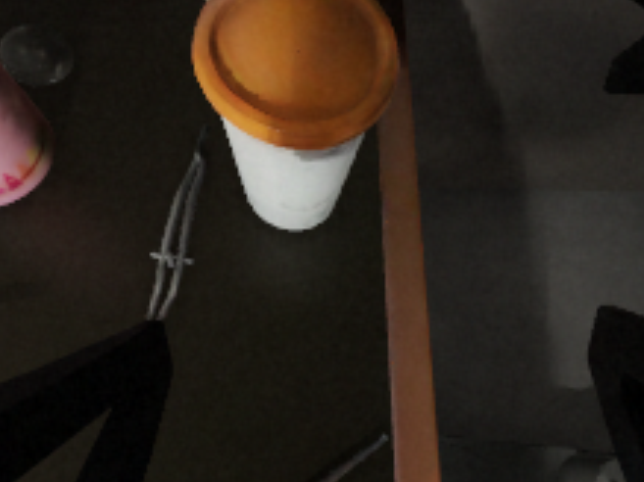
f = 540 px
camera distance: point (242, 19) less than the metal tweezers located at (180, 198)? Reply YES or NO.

YES

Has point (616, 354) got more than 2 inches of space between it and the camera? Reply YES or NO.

YES

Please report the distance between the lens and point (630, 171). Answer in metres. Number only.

1.116

